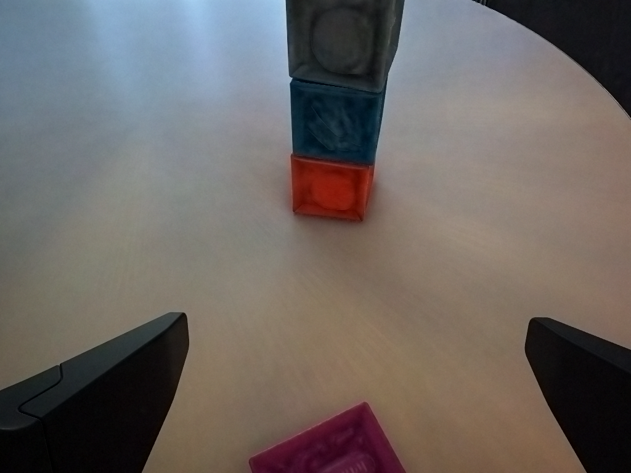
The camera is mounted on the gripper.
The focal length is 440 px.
Q: Is the dark blue block @ [336, 121] set back farther from the camera than point [437, 106]?
A: No.
Q: Where along the depth axis is the red orange block @ [328, 197], counting from the camera?
A: Around 319 millimeters.
Q: From the camera's viewpoint, is point [166, 87] closer in than point [291, 265]?
A: No.
Q: Point [434, 88] is how far from the camera?
A: Around 452 millimeters.
Q: Is point [262, 265] further away from the camera than point [419, 101]?
A: No.
Q: point [355, 63] further than 400 millimeters from cam
A: No.
